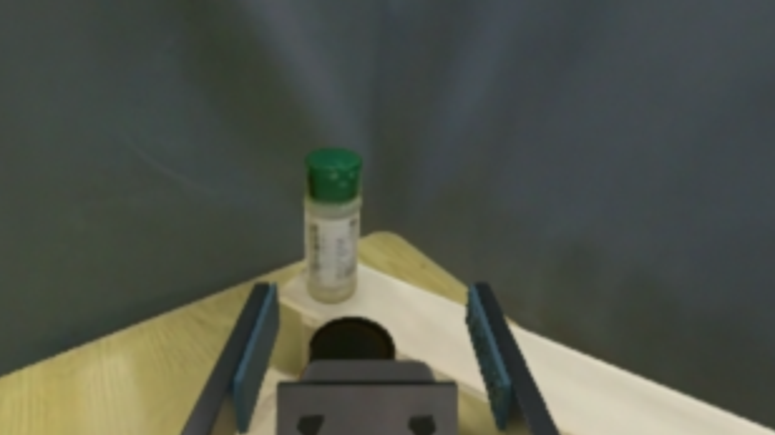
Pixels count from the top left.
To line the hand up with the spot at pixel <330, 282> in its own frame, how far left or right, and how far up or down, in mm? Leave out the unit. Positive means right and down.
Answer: (-27, 52)
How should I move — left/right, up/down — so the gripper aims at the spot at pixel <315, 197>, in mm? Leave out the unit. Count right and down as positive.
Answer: (-33, -9)
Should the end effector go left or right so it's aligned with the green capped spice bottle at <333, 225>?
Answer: left
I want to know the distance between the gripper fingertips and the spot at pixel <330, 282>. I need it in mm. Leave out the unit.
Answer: 114
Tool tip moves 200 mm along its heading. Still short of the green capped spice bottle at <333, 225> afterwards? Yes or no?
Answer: No.
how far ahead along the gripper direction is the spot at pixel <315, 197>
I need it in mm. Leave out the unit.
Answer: 92
